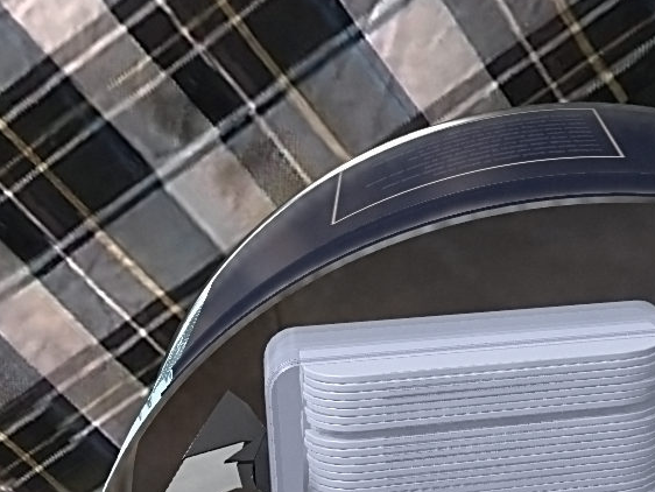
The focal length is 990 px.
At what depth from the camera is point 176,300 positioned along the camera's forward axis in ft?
0.955

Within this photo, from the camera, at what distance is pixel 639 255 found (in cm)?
27.1

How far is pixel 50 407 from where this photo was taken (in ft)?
1.010

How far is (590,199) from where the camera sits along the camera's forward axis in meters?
0.201

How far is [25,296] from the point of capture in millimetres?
293

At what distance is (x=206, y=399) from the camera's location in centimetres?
29.0

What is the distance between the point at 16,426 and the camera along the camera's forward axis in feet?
1.021

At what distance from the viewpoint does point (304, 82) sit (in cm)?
26.3

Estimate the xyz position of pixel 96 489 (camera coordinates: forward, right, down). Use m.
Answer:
(0.319, -0.071, 0.076)

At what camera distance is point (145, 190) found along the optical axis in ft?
0.913
